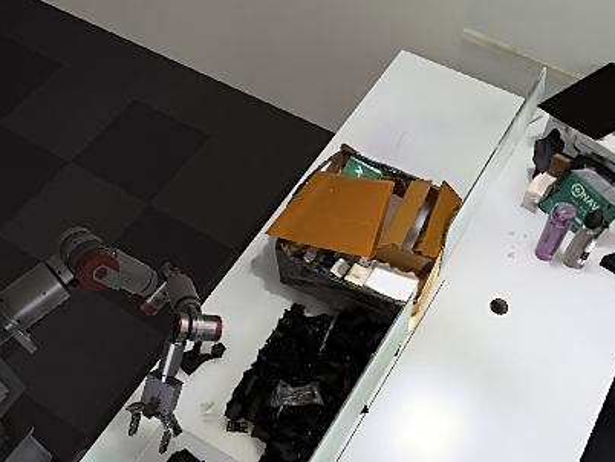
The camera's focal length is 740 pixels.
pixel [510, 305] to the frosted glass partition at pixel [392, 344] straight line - 0.47 m
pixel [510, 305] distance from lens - 2.34 m
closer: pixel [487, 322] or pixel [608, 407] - Pixel [487, 322]
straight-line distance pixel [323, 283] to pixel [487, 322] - 0.53 m
